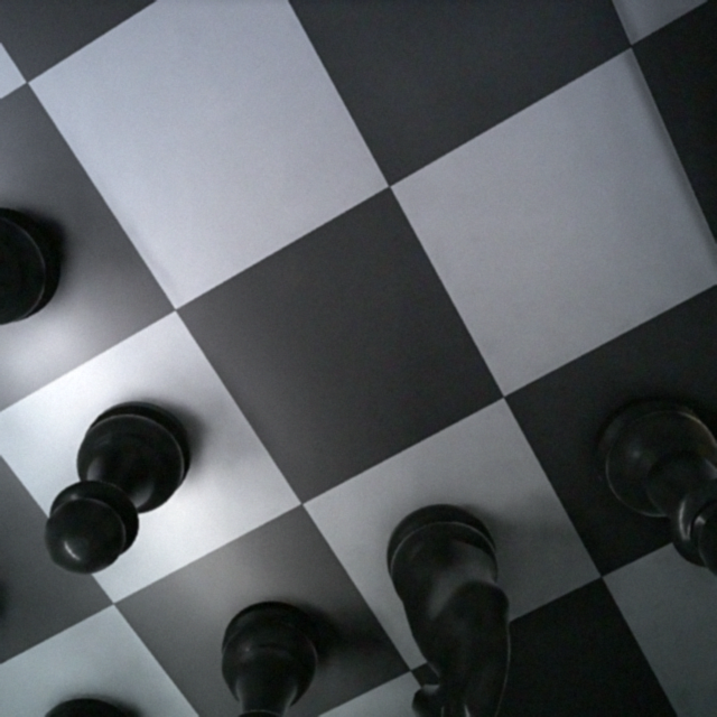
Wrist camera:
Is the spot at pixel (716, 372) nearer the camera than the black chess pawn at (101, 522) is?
no
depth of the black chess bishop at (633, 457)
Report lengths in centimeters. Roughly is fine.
I'd estimate 8 cm.
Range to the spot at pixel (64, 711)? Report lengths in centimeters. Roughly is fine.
I'd say 10 cm.
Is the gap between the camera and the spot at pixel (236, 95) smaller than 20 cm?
yes
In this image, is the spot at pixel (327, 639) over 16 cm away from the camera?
no
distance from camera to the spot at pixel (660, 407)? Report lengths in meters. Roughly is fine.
Looks like 0.09 m.
